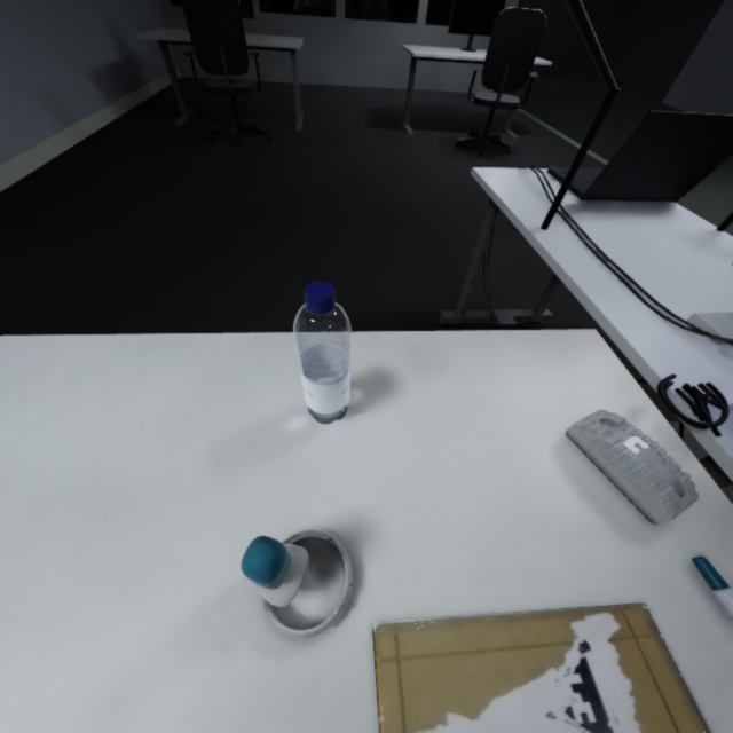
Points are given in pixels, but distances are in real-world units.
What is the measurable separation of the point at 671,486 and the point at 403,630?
35.0cm

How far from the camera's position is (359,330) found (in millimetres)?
1623

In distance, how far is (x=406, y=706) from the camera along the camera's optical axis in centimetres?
27.2

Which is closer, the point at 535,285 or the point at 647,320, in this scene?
the point at 647,320

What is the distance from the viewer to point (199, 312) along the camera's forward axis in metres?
1.646

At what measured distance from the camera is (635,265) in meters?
0.742

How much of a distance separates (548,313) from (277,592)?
5.772 ft

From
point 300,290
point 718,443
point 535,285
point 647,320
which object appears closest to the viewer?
point 718,443

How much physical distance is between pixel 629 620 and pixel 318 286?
465 millimetres

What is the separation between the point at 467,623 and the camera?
1.019ft

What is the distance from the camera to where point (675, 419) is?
137.1 centimetres

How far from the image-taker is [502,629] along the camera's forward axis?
0.309 metres

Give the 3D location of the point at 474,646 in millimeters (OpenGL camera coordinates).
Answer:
(105, -271, -300)

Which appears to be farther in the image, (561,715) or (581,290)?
(581,290)

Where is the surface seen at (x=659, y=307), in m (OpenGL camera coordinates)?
(0.604, 0.122, -0.639)

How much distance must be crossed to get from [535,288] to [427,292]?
0.705 metres

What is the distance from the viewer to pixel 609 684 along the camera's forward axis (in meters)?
0.288
